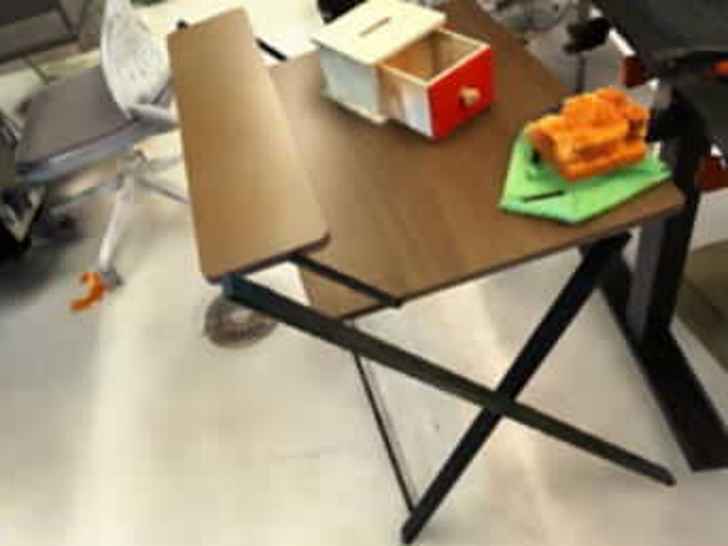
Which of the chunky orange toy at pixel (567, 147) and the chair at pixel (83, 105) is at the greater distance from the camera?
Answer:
The chair.
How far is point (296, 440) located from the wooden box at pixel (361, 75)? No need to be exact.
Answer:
0.8 m.
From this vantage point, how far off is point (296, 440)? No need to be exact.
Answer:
1.5 m.
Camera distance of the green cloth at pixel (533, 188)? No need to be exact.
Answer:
0.9 m.
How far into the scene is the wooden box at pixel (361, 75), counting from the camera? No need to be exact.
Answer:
1.0 m.
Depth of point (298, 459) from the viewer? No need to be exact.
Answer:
1.4 m.
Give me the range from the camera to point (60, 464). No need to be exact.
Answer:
1.5 m.
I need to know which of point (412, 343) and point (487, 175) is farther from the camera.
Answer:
Point (412, 343).
